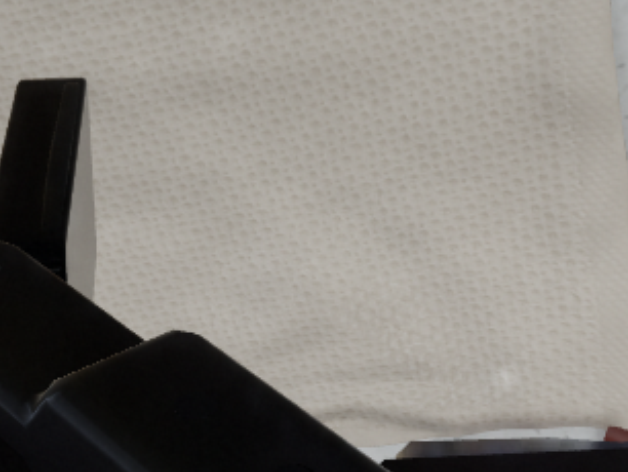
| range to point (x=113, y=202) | 52.3 cm |
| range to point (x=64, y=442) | 9.6 cm |
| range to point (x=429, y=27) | 47.2 cm |
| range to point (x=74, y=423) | 9.4 cm |
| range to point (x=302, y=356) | 55.8 cm |
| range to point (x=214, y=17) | 47.6 cm |
